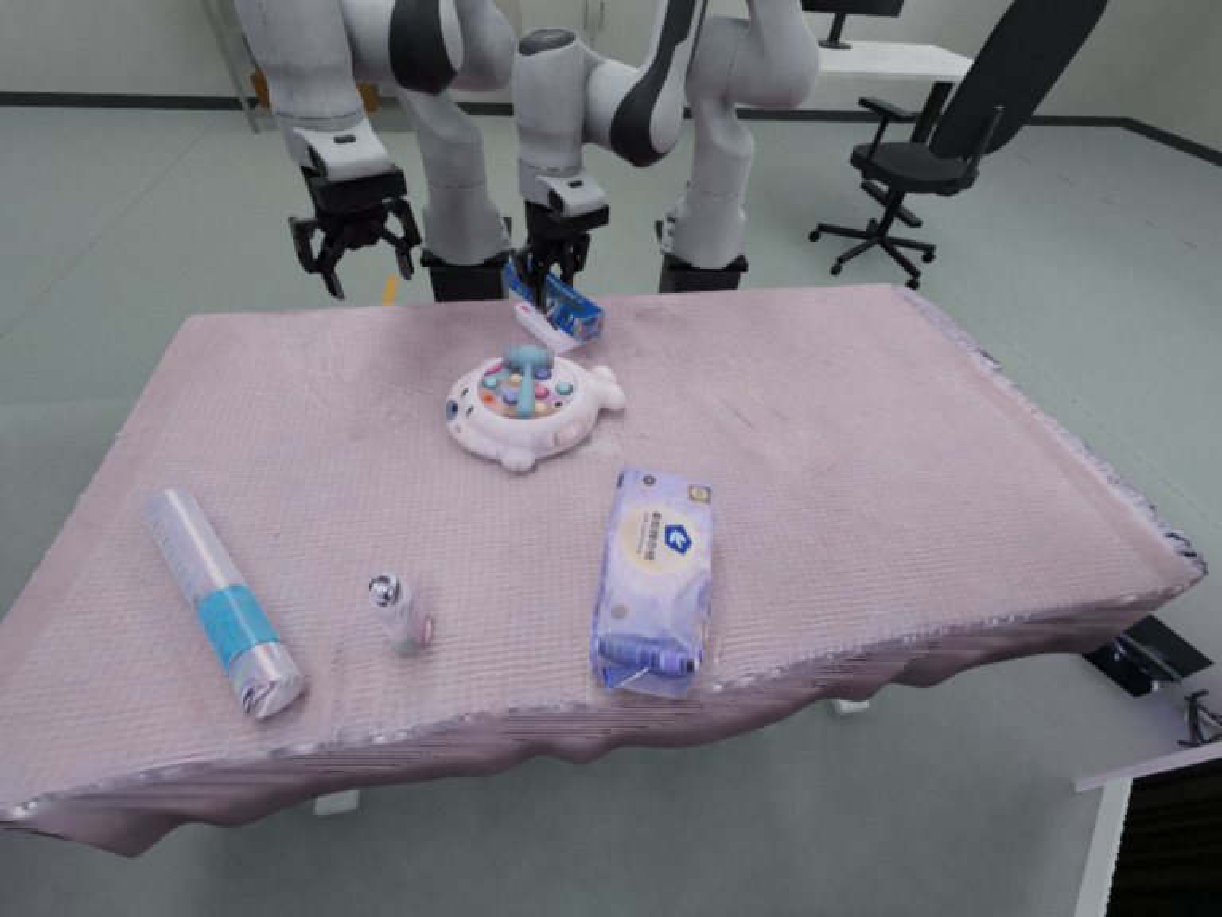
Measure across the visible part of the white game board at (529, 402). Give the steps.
Actual span ~ 23.8 cm
Opposite edges: (456, 440), (599, 366)
Apparent span = sqrt((599 - 456)**2 + (440 - 366)**2) = 161 px
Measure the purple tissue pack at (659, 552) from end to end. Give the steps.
Actual span ~ 22.3 cm
Opposite edges: (640, 692), (671, 474)
Apparent span = sqrt((671 - 640)**2 + (692 - 474)**2) = 220 px
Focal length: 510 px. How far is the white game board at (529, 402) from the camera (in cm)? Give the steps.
Distance from the camera = focal length * actual span / apparent span = 510 * 23.8 / 161 = 75.4 cm
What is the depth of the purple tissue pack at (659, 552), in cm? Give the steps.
Distance from the camera = focal length * actual span / apparent span = 510 * 22.3 / 220 = 51.7 cm
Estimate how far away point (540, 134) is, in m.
0.636
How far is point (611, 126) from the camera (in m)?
0.641
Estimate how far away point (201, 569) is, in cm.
51.1
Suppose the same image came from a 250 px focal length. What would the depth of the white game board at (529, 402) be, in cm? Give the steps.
Distance from the camera = focal length * actual span / apparent span = 250 * 23.8 / 161 = 37.0 cm
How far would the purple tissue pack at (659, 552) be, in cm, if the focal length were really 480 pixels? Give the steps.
Distance from the camera = focal length * actual span / apparent span = 480 * 22.3 / 220 = 48.7 cm
